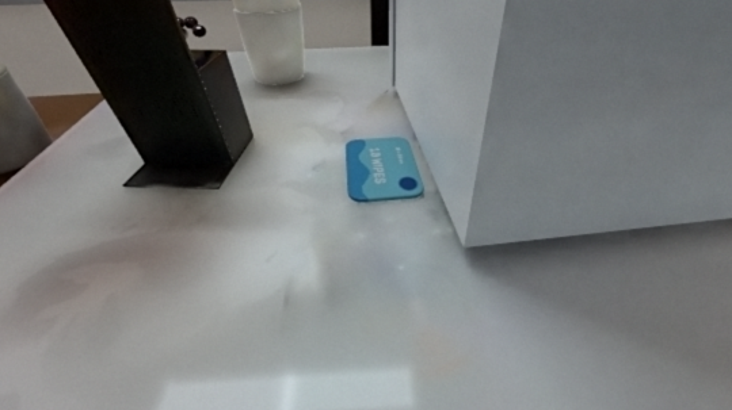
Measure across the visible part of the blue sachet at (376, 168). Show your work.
True span ≈ 6.2 cm
Edge pixels: (347, 171), (417, 166)
Span in pixels = √((417 − 347)² + (171 − 166)²) = 70 px
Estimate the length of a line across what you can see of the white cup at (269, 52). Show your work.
True span ≈ 8.9 cm
Edge pixels: (267, 12), (272, 85)
Span in pixels = √((272 − 267)² + (85 − 12)²) = 73 px
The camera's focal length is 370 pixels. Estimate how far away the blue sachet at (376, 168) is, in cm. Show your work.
Depth = focal length × true span ÷ span in pixels = 370 × 6.2 ÷ 70 = 32.8 cm
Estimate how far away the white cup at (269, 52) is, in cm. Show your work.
Depth = focal length × true span ÷ span in pixels = 370 × 8.9 ÷ 73 = 45.1 cm
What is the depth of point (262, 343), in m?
0.199
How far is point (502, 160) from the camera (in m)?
0.199
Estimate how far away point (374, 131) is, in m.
0.387
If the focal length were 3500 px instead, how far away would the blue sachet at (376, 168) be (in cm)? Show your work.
Depth = focal length × true span ÷ span in pixels = 3500 × 6.2 ÷ 70 = 310.0 cm
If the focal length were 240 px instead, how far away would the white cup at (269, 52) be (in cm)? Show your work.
Depth = focal length × true span ÷ span in pixels = 240 × 8.9 ÷ 73 = 29.3 cm
